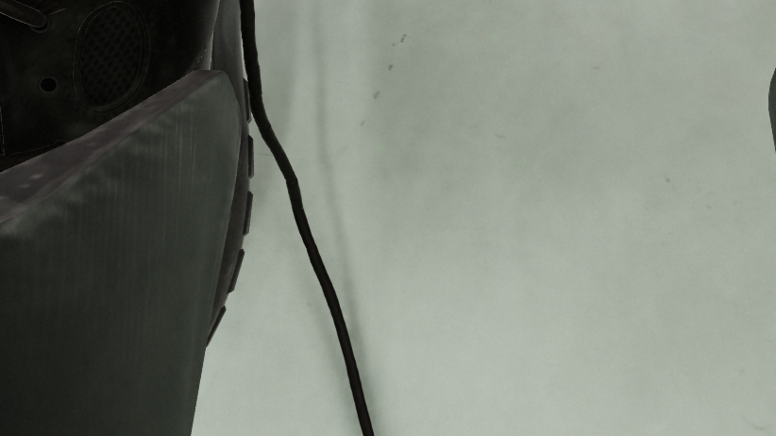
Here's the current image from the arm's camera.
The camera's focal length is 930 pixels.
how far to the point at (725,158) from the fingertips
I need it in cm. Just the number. 27.0
